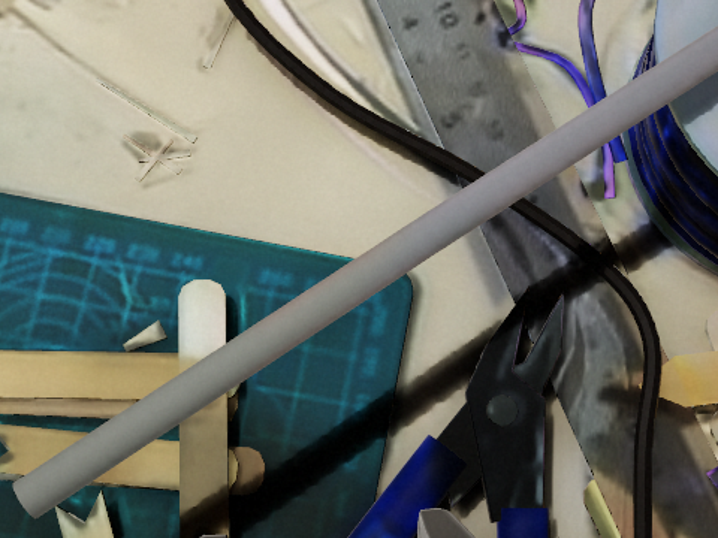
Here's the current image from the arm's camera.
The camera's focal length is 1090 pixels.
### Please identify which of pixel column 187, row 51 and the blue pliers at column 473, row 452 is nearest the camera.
the blue pliers at column 473, row 452

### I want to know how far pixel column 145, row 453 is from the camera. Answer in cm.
about 23.0cm

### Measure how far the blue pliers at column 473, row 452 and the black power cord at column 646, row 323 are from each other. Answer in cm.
about 4.6cm

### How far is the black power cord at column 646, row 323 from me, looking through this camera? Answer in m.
about 0.231m

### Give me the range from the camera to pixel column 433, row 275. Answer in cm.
about 24.6cm

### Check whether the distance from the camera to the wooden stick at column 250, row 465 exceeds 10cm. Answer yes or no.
yes

